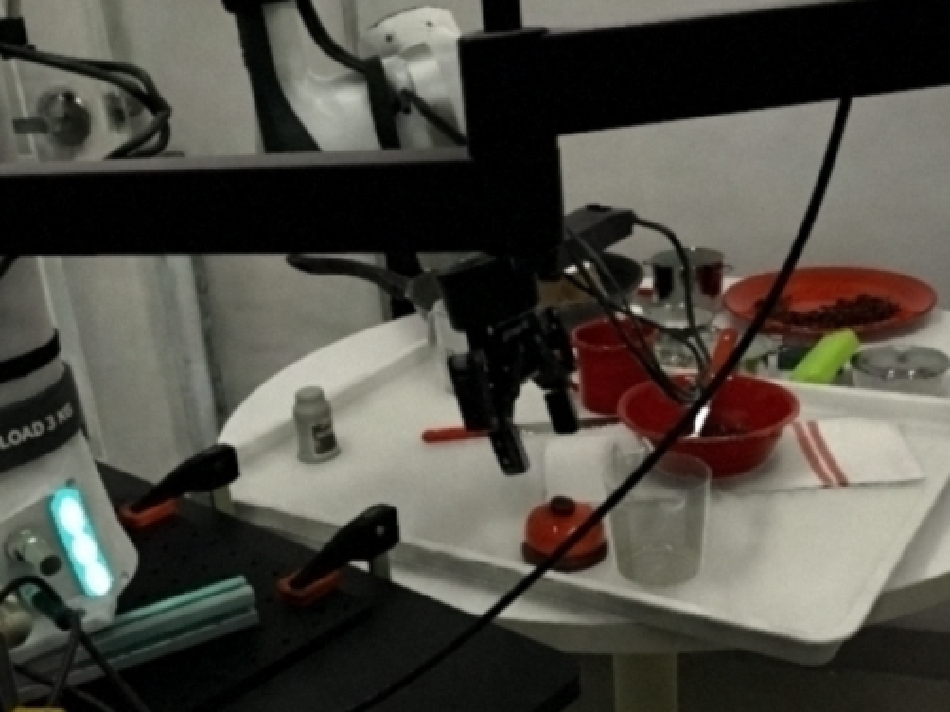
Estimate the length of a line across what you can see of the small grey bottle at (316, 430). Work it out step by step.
Real span ≈ 7.7 cm
Opposite edges: (312, 386), (319, 463)
Apparent span = sqrt((319 - 312)^2 + (463 - 386)^2) = 77 px
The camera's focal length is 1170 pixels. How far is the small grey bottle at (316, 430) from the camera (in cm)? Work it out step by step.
Depth = focal length * real span / apparent span = 1170 * 7.7 / 77 = 117.0 cm
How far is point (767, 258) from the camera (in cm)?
173.3
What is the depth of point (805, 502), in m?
1.01
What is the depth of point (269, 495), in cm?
111.0
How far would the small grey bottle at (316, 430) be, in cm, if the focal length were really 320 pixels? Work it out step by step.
Depth = focal length * real span / apparent span = 320 * 7.7 / 77 = 32.0 cm
